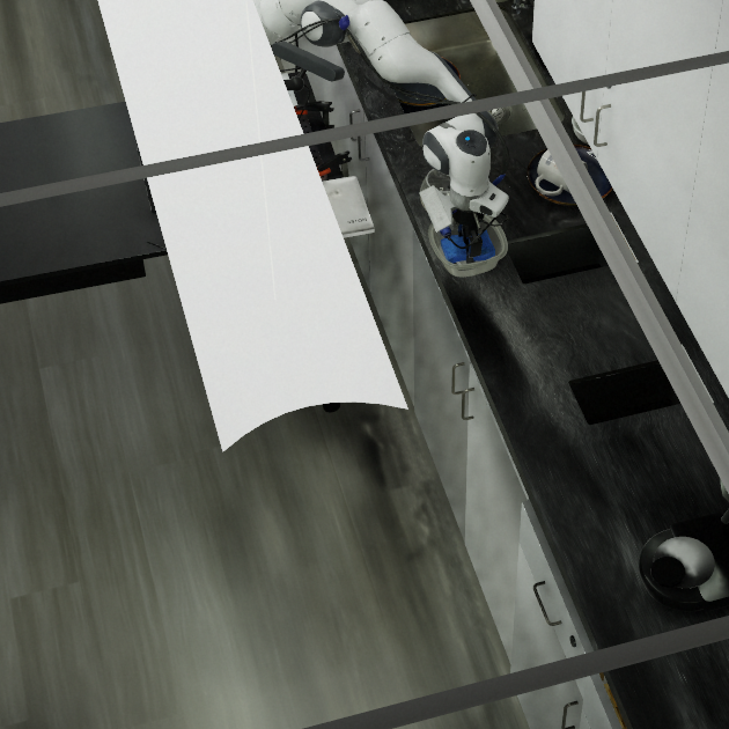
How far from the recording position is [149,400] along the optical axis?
4.84m

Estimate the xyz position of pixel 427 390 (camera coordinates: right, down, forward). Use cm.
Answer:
(16.4, 6.8, 440.2)

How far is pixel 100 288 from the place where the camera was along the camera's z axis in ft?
16.87

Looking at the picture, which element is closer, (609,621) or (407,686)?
(609,621)

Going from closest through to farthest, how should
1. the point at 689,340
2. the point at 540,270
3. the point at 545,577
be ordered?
the point at 545,577 < the point at 689,340 < the point at 540,270

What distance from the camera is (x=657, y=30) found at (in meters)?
3.01

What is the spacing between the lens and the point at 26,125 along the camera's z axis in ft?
14.82

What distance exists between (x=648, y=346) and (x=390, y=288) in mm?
1037

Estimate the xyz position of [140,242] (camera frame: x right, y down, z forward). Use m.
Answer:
(-0.556, -0.304, 4.213)

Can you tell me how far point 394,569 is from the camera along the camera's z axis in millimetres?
4435

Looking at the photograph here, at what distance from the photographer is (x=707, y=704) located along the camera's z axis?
3.17 meters

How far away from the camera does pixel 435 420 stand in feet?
14.38

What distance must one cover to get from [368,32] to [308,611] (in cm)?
150.5

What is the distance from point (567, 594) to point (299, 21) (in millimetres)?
1482

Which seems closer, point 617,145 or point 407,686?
point 617,145

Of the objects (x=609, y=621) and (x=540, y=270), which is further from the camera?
(x=540, y=270)

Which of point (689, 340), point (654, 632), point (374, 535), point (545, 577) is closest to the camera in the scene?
point (654, 632)

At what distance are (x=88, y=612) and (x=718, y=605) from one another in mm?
1780

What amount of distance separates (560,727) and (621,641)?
1.593 ft

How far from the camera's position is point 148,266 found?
204.65 inches

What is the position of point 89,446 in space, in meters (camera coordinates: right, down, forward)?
(-0.765, 0.227, 4.739)

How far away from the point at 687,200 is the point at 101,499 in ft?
7.02

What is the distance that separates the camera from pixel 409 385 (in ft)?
15.33
